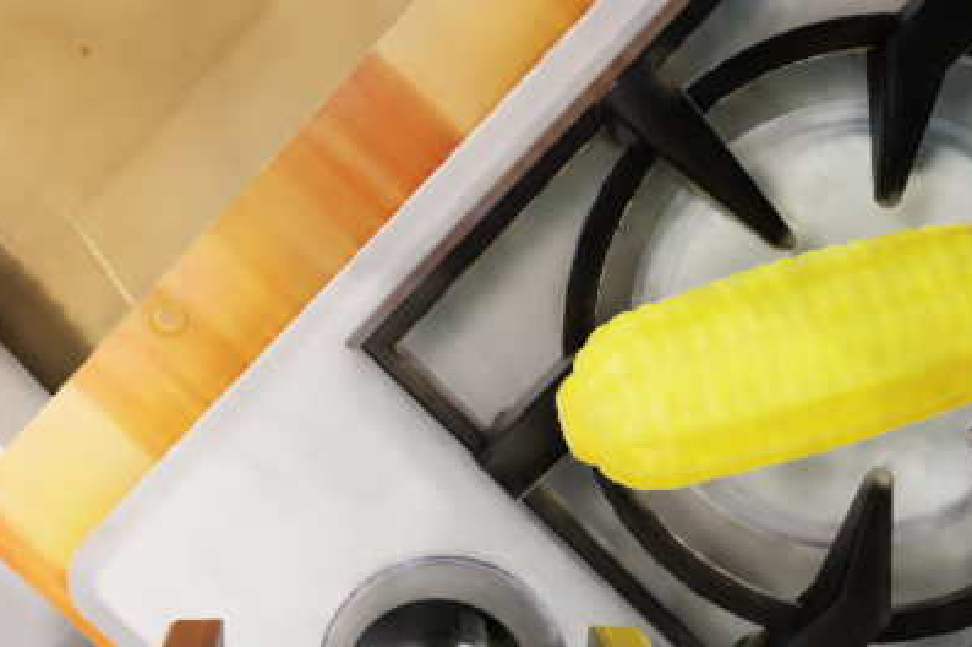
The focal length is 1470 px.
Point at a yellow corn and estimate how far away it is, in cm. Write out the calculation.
Location: (943, 344)
Edge pixels: (802, 252), (856, 440)
Span in the image = √((856 − 802)² + (440 − 252)²) = 196 px
Actual span ≈ 3.3 cm
Depth = focal length × actual span ÷ span in the image = 1470 × 3.3 ÷ 196 = 24.8 cm
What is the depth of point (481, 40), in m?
0.289
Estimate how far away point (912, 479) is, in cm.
27.9
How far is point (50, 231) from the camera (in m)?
0.380
